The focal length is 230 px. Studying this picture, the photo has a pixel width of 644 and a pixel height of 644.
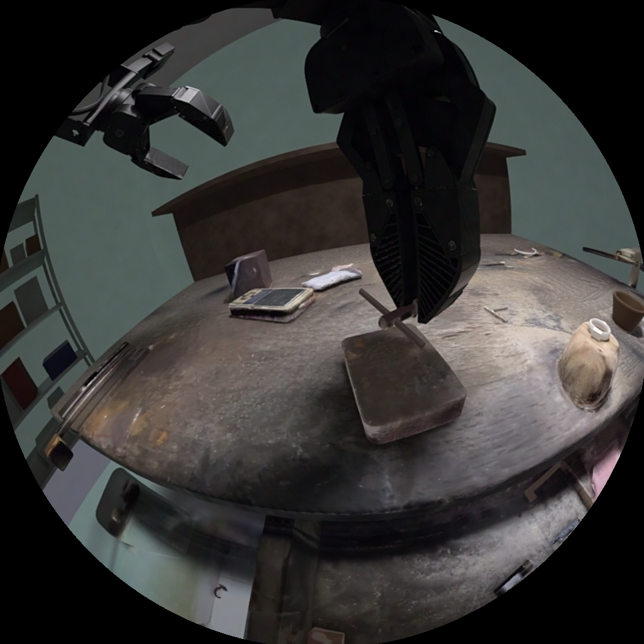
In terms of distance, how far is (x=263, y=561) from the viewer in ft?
0.259

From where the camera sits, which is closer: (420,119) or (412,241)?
(420,119)

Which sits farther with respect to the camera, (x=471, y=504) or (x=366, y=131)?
(x=471, y=504)

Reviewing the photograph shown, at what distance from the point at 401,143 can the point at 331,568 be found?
0.936 ft

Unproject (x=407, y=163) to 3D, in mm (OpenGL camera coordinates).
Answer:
(37, 70, -77)

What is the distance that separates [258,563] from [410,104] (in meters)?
0.260

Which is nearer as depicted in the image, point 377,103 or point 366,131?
point 377,103

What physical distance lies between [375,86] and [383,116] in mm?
19

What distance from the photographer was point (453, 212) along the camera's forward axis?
0.072m

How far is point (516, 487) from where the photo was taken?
4.50 inches

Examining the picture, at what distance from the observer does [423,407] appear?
0.335ft

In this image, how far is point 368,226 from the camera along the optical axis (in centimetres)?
11.8

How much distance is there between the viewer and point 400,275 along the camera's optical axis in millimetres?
115

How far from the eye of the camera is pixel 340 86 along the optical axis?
6.3cm

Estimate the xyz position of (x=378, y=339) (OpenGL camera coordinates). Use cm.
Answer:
(4.2, -1.3, -16.3)

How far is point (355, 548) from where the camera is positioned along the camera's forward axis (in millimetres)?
120

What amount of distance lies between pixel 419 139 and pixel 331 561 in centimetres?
28.6

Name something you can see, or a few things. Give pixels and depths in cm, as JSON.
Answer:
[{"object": "pocket digital scale", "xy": [288, 302], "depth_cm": 26.9}, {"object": "grey-brown block", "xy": [387, 369], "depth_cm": 13.4}]
